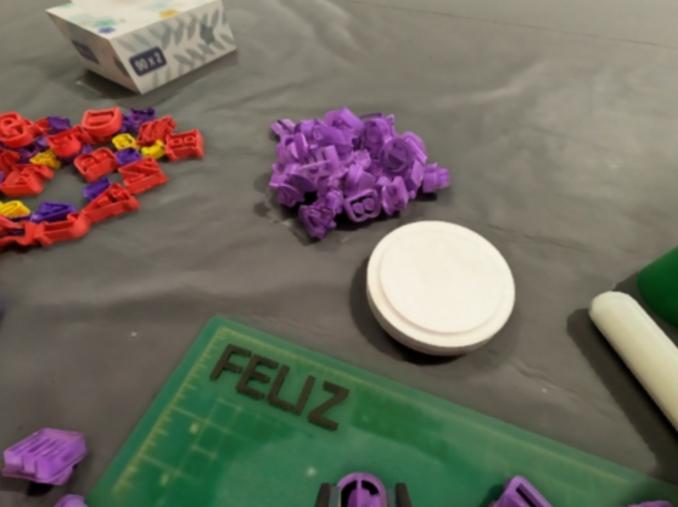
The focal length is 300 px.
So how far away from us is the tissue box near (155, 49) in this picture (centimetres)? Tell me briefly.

The distance from the camera to the tissue box near (155, 49) is 38.0 centimetres.

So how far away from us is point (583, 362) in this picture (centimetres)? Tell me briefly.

The distance from the camera to point (583, 362) is 17.0 centimetres.

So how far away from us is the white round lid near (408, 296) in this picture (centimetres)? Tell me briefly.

The distance from the camera to the white round lid near (408, 296) is 18.8 centimetres.

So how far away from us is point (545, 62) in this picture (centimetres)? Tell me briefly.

The distance from the camera to point (545, 62) is 39.8 centimetres.

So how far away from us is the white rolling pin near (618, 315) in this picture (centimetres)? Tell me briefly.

The distance from the camera to the white rolling pin near (618, 315) is 16.3 centimetres.

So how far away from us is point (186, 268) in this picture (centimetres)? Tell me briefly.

The distance from the camera to point (186, 268) is 23.7 centimetres.

